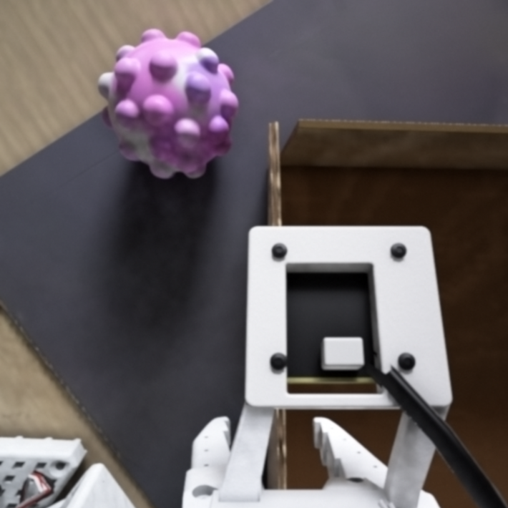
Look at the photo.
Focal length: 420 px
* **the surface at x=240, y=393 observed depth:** 25.1 cm
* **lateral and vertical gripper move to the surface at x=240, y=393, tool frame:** 2.1 cm left and 1.6 cm down
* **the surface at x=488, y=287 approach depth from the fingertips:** 7.8 cm
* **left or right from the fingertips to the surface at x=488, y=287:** Right
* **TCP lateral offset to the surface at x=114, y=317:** 9.2 cm left
